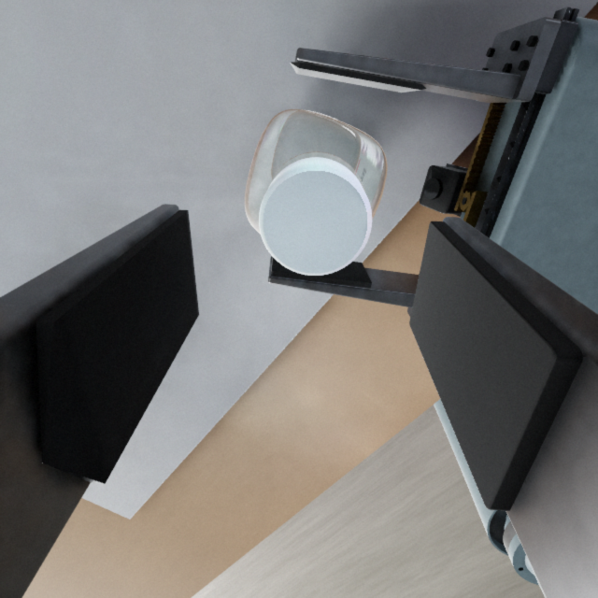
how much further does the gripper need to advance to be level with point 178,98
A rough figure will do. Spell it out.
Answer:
twenty-three centimetres
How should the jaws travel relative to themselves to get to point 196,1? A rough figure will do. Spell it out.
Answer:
left: eight centimetres, up: ten centimetres and forward: twenty-three centimetres
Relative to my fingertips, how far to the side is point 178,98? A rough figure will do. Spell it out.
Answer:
left: ten centimetres
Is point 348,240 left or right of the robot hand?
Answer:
right
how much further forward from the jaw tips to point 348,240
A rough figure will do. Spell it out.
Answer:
three centimetres
